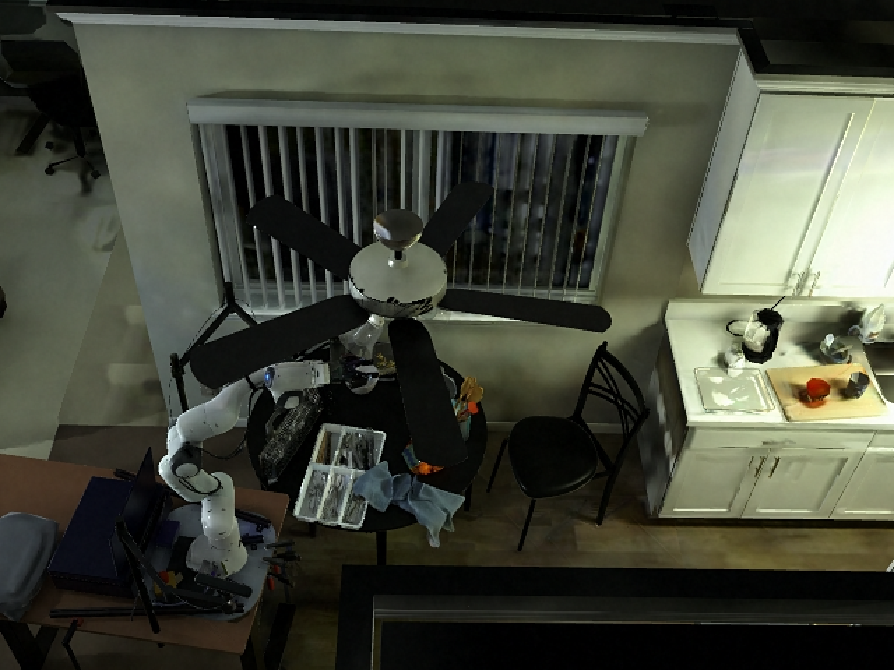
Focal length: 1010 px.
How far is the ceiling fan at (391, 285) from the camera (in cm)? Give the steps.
Physical size ~ 28.6 cm
Edge pixels: (349, 279), (445, 293)
Size in pixels = sqrt((445 - 349)**2 + (293 - 279)**2) = 97 px
Distance from the camera = focal length * physical size / size in pixels = 1010 * 28.6 / 97 = 297.8 cm
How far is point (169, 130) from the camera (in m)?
4.064
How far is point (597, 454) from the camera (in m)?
4.817
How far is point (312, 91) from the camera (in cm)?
394.3
